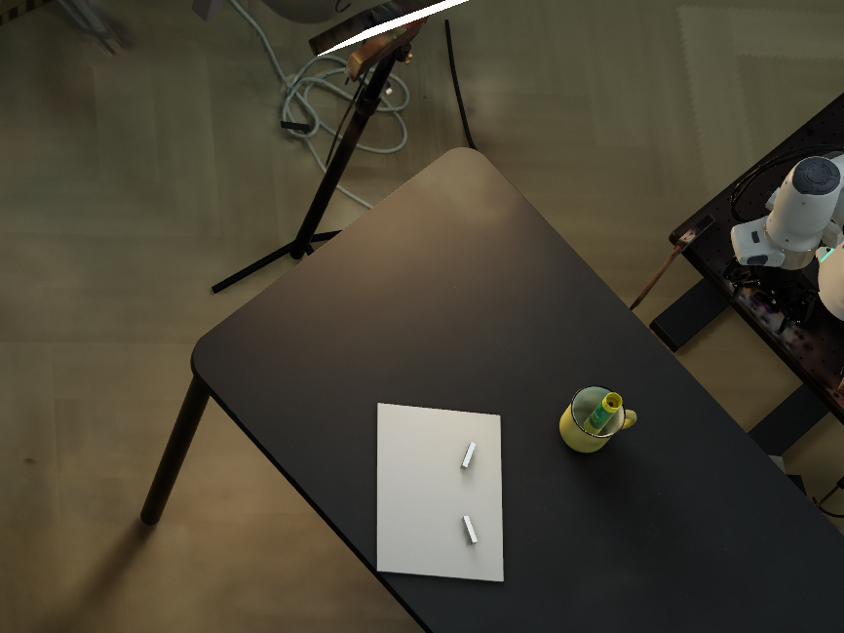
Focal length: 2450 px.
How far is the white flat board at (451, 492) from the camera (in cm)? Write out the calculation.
Physical size ≈ 21.4 cm
Endpoints: (377, 492), (501, 492)
Apparent size = 501 - 377 = 124 px
Distance from the camera = focal length · physical size / apparent size = 2450 · 21.4 / 124 = 422.8 cm
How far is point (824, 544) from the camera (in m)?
4.203
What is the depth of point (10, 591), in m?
4.609
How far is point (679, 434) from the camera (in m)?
4.215
